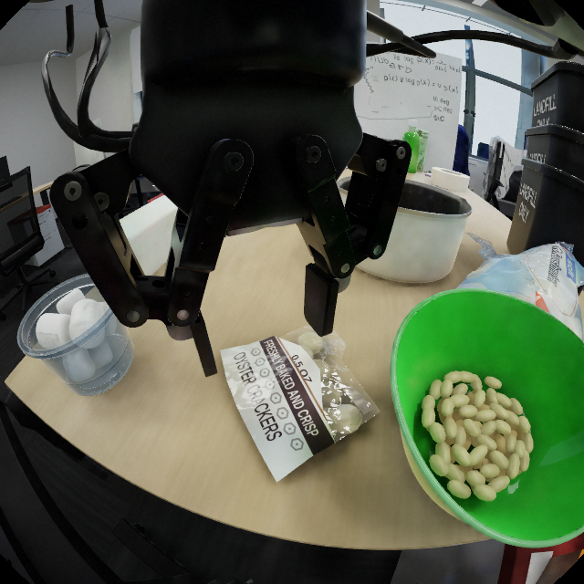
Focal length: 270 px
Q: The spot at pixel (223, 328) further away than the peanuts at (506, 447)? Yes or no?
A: yes
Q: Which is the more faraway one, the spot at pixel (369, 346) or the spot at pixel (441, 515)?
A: the spot at pixel (369, 346)
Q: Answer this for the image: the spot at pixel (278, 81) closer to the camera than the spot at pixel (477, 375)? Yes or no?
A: yes
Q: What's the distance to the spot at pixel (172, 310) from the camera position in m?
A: approximately 0.091 meters
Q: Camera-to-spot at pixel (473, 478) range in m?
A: approximately 0.095 meters
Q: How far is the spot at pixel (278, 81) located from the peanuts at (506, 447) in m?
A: approximately 0.210 meters
